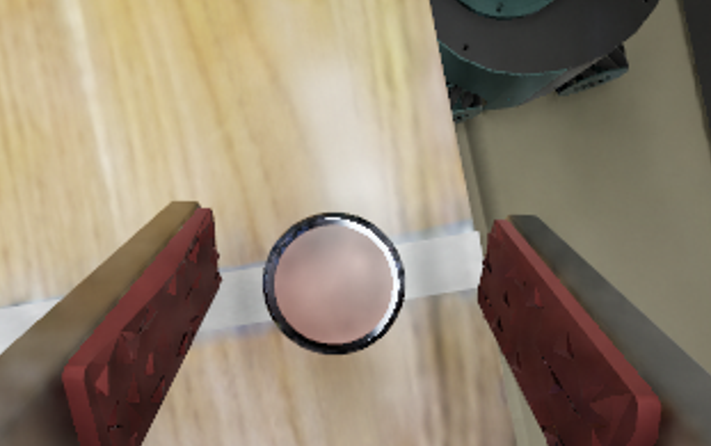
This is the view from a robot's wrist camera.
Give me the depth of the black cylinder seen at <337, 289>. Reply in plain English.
The depth is 5.3 cm.
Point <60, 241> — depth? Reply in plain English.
Depth: 12.7 cm.
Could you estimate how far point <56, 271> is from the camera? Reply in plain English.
Close to 12.6 cm.
